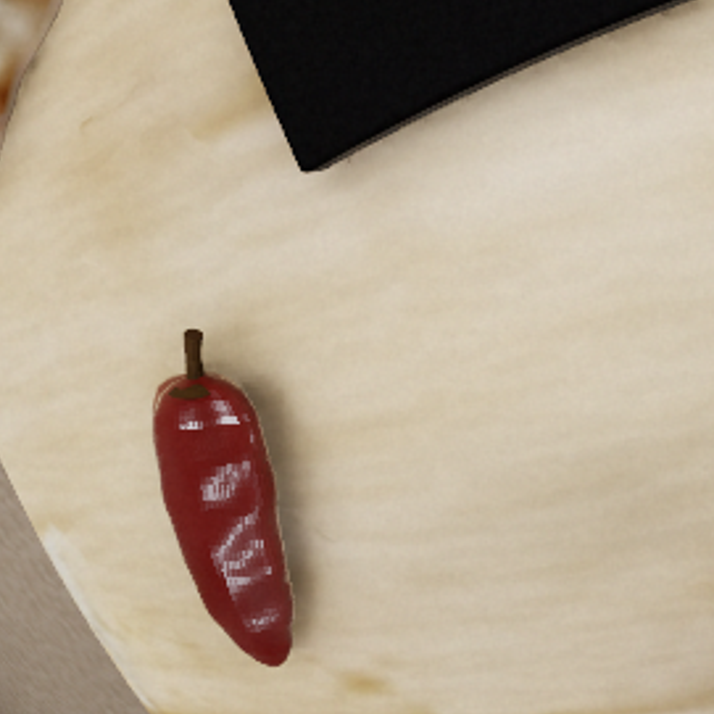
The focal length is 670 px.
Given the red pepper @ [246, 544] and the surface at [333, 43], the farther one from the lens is the red pepper @ [246, 544].
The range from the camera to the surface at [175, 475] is twenty-two centimetres.
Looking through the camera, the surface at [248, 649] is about twenty-five centimetres away.
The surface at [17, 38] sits twenty-two centimetres from the camera.
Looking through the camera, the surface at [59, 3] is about twenty-two centimetres away.
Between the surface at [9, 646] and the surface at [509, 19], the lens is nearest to the surface at [509, 19].
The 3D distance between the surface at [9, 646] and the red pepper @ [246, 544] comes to one hundred forty-three centimetres.
